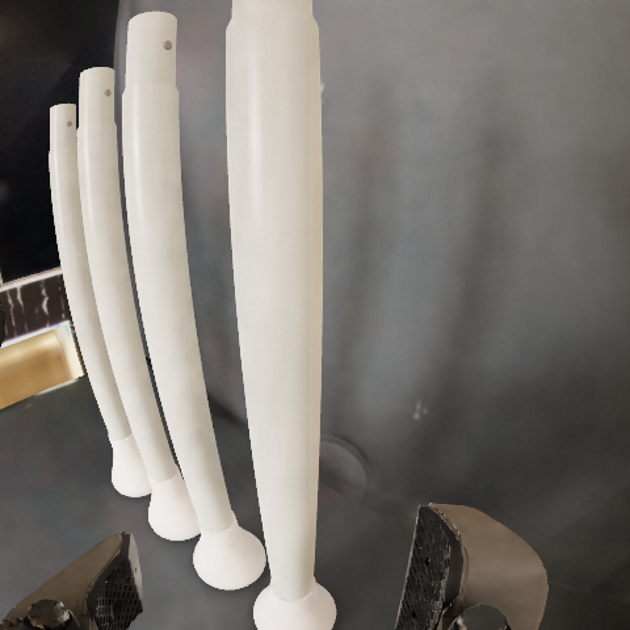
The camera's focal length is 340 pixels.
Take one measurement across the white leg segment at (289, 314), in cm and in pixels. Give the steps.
Actual size ≈ 2.5 cm
Edge pixels: (237, 316), (322, 313)
Apparent size = √((322 − 237)² + (316 − 313)²) = 85 px
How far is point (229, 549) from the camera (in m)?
0.224
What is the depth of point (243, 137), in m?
0.078
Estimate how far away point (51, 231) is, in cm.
49.0
